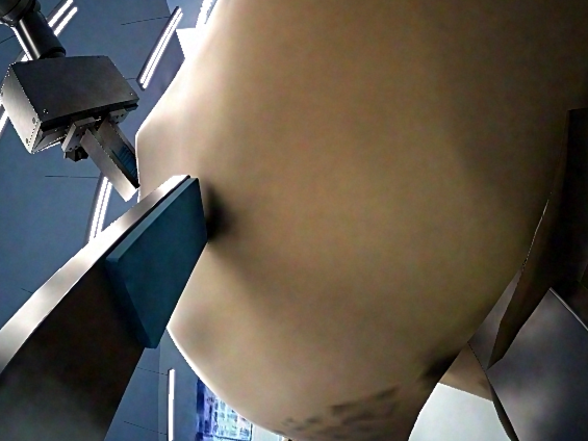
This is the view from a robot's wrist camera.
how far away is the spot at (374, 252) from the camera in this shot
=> Approximately 0.043 meters.
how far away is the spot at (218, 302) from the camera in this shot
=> Approximately 0.092 meters.
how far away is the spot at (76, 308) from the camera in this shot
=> Approximately 0.029 meters.
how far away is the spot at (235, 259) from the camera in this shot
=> Approximately 0.074 meters.
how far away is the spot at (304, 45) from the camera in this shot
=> Approximately 0.039 meters.
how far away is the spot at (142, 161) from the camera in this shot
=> Approximately 0.209 meters.
